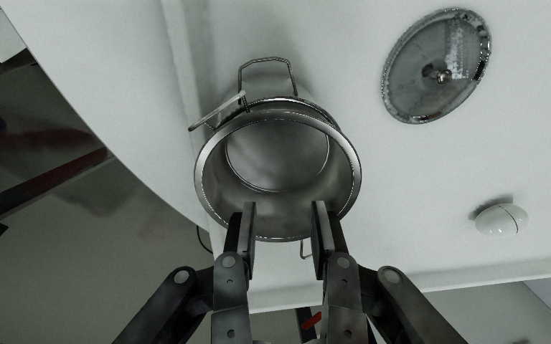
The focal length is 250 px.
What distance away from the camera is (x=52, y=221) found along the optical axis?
1168 mm

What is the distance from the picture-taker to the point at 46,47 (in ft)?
0.580

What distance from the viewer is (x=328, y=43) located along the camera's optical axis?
0.635 feet

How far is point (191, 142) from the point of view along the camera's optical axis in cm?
20.0

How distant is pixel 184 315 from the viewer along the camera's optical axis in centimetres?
10.2

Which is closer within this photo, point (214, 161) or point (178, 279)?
point (178, 279)

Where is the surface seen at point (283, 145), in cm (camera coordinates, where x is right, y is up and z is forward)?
(0.6, 1.9, 18.4)

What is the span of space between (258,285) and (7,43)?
58.0 centimetres

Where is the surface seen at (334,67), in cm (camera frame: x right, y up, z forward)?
(4.9, 8.6, 20.4)

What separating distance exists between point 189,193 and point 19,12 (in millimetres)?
182

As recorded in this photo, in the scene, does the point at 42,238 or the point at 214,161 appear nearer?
the point at 214,161

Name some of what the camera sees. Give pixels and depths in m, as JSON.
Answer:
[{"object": "steel pot", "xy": [290, 88], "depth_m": 0.172}, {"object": "toy egg", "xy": [493, 217], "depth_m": 0.313}, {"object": "pot lid", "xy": [435, 84], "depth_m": 0.221}]

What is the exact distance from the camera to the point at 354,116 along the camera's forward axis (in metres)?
0.232

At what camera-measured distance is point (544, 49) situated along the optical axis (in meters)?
0.218

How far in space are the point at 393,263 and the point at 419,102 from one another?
0.863 feet

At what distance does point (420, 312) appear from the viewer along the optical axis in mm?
87

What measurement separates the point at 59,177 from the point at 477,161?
3.173 feet

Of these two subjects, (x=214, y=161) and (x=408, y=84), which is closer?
(x=214, y=161)
